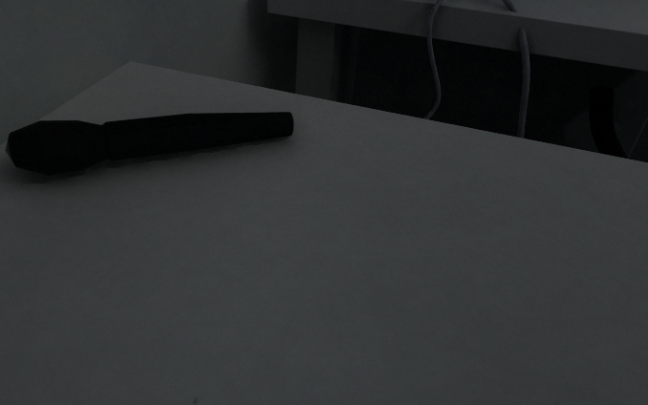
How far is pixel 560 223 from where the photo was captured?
0.790 ft

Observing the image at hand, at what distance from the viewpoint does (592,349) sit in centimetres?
18.4

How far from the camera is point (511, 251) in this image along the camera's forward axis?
0.730 ft

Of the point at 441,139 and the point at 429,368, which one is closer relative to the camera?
the point at 429,368

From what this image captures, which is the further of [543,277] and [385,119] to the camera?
[385,119]

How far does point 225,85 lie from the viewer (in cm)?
33.1

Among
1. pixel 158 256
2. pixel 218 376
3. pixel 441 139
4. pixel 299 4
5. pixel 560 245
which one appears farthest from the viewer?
pixel 299 4

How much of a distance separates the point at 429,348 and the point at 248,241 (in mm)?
83

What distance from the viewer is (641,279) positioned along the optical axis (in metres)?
0.215

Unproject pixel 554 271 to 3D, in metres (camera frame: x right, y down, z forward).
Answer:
(0.094, 0.028, 0.215)

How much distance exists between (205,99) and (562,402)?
0.242m

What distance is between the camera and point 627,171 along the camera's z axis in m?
0.281

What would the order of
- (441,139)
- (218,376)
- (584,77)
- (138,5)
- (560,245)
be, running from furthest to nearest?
(584,77) > (138,5) > (441,139) > (560,245) > (218,376)

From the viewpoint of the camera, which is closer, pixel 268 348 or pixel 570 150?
pixel 268 348

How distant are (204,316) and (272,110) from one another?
0.516ft

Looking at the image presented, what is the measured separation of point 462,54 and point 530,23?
1.437ft

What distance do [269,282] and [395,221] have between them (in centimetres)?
6.7

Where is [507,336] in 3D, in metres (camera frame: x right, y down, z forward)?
(0.064, 0.047, 0.186)

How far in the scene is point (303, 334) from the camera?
180mm

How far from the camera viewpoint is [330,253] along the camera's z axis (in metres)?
0.213

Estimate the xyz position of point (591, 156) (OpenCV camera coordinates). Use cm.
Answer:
(14.8, -2.6, 29.2)

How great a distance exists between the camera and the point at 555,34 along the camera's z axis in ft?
1.534

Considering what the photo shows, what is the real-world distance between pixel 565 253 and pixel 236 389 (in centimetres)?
14.8
